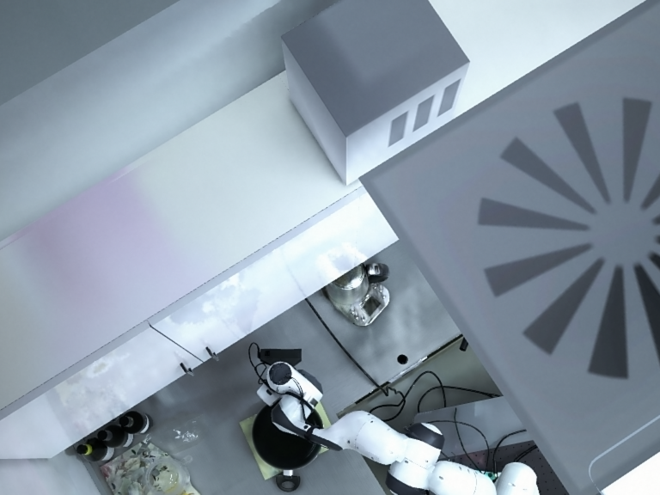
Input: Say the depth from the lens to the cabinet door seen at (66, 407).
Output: roughly 2.25 m
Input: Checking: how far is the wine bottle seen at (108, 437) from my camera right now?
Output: roughly 2.98 m
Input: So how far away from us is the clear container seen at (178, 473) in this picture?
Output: roughly 3.00 m
